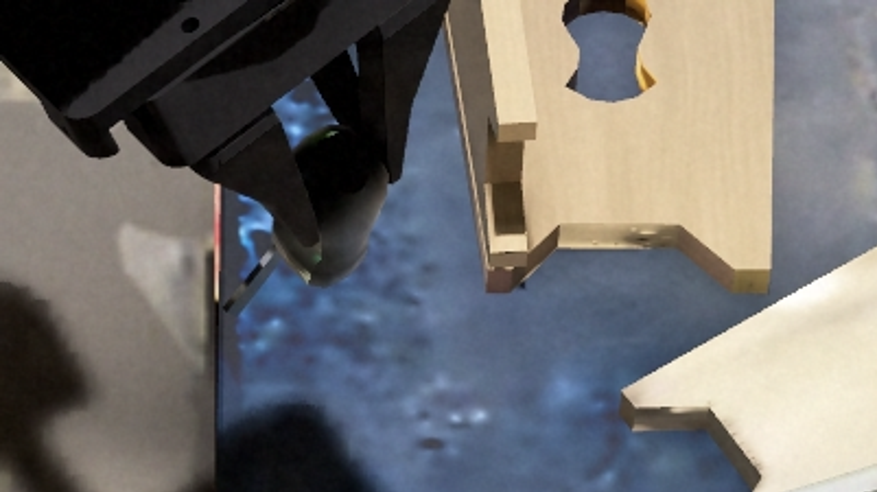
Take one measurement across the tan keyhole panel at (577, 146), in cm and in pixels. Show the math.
Actual span ≈ 8.4 cm
Endpoints: (462, 146), (772, 146)
Apparent span = 772 − 462 = 310 px
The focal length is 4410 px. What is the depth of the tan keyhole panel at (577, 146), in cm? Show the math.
Distance from the camera = focal length × actual span ÷ apparent span = 4410 × 8.4 ÷ 310 = 119.5 cm
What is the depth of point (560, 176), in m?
1.177
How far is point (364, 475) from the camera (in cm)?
112.2
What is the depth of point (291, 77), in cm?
89.4
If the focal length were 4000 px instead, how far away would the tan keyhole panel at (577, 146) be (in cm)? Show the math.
Distance from the camera = focal length × actual span ÷ apparent span = 4000 × 8.4 ÷ 310 = 108.4 cm
